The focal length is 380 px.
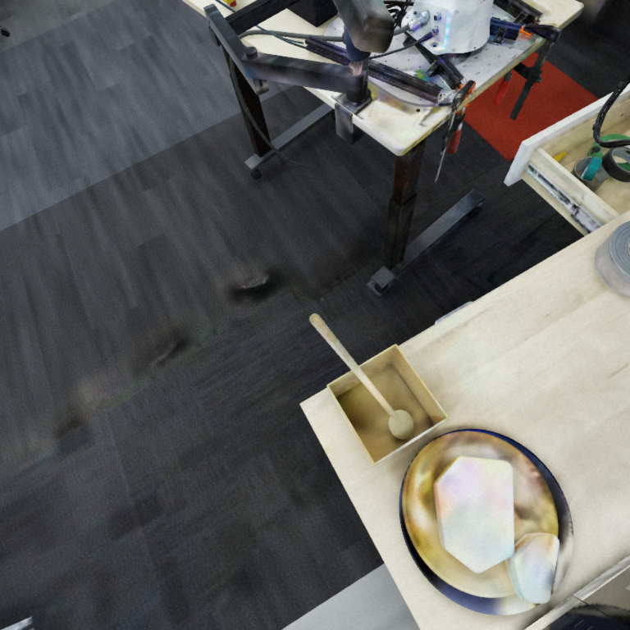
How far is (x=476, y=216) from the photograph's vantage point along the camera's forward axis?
1.818m

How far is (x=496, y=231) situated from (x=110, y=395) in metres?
1.895

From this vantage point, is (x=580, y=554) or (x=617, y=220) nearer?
(x=580, y=554)

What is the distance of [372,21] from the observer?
0.356 meters

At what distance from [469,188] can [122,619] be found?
2.291 metres

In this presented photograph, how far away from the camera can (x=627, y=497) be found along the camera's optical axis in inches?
22.86

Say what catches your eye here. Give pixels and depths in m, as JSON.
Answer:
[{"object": "beige rod", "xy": [399, 420], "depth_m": 0.627}, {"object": "white block", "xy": [475, 536], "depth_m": 0.543}]

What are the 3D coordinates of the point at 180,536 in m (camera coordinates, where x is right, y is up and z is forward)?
(-0.503, -0.829, 1.436)

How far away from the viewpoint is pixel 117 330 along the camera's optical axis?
71.28 inches

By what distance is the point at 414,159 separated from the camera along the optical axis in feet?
3.637

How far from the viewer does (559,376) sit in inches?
25.97

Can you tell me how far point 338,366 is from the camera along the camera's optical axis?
1.616 metres

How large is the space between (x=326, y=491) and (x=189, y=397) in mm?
689

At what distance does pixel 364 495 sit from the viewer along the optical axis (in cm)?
62.4

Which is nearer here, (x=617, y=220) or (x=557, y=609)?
(x=557, y=609)

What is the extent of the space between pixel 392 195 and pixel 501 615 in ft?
3.573

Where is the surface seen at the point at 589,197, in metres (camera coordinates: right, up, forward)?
(0.627, 0.269, 0.876)

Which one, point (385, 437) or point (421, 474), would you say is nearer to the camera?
point (421, 474)
